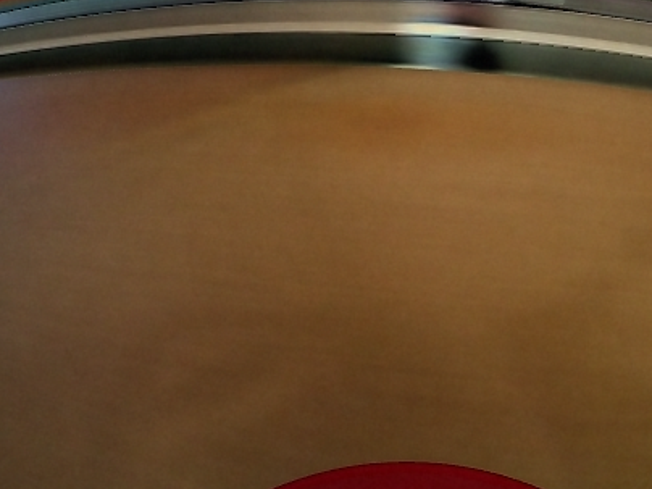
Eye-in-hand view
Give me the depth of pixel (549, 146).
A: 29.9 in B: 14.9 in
B

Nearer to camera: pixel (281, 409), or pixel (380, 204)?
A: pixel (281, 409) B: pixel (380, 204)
A

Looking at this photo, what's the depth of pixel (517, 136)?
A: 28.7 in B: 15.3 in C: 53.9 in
B

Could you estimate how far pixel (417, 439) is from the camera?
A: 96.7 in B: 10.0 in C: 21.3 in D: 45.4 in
B

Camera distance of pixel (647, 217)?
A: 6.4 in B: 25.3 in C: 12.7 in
C

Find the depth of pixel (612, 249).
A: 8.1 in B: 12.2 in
B

